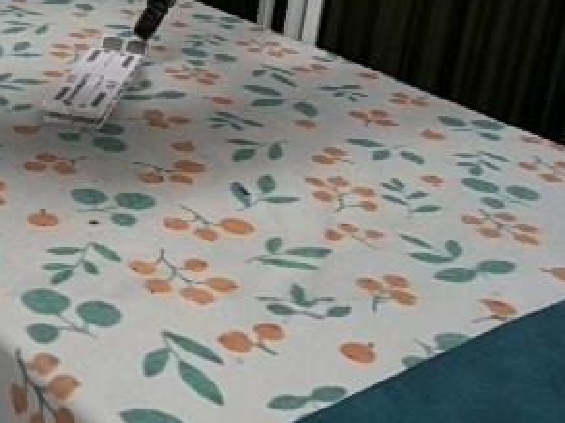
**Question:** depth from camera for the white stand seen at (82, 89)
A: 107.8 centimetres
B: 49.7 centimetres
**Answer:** A

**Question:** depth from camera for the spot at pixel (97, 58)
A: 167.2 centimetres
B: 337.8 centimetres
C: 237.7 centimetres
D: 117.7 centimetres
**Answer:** D

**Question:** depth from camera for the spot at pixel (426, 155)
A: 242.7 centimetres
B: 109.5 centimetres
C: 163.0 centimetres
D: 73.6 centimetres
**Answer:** B

